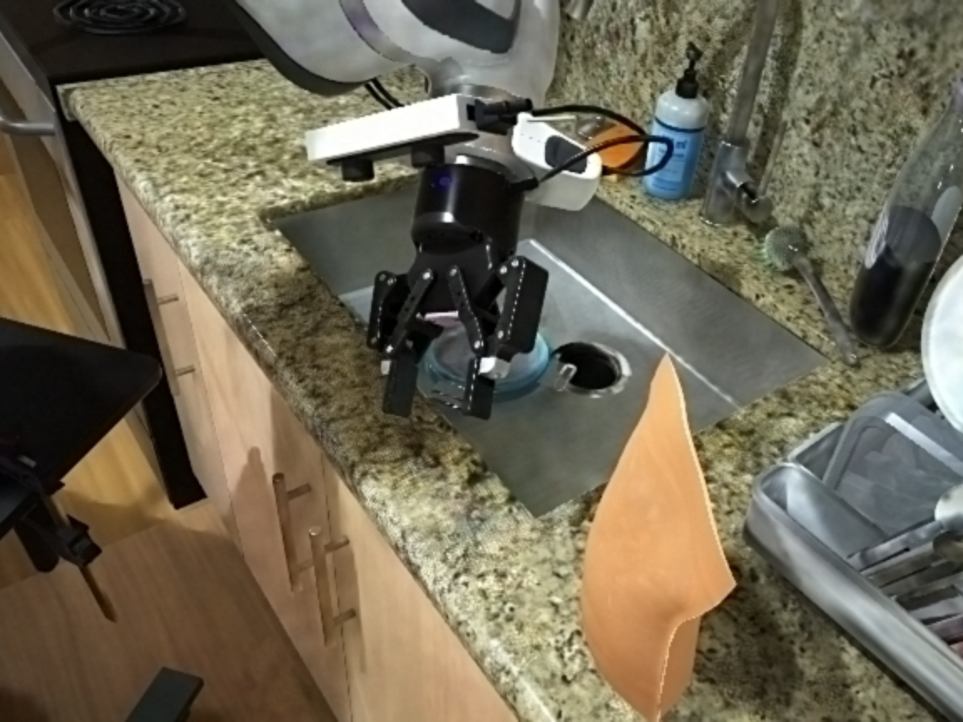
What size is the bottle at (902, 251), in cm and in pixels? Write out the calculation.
Real span ≈ 23.8 cm
Edge pixels: (864, 342), (962, 113)
Span in the image = √((962 − 864)² + (342 − 113)²) = 249 px
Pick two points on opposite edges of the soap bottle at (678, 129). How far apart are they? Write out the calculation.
Real span ≈ 18.6 cm
Edge pixels: (664, 200), (695, 46)
Span in the image = √((695 − 664)² + (200 − 46)²) = 157 px
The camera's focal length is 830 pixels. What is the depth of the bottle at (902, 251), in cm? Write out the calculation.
Distance = focal length × real span / span in the image = 830 × 23.8 / 249 = 79.3 cm
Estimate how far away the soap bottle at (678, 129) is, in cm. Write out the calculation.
Distance = focal length × real span / span in the image = 830 × 18.6 / 157 = 98.3 cm
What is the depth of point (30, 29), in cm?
116.7
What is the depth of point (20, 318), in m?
1.97
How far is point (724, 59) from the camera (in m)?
1.01
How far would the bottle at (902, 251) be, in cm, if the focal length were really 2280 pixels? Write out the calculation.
Distance = focal length × real span / span in the image = 2280 × 23.8 / 249 = 217.9 cm
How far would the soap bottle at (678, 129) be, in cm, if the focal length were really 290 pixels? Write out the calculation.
Distance = focal length × real span / span in the image = 290 × 18.6 / 157 = 34.4 cm
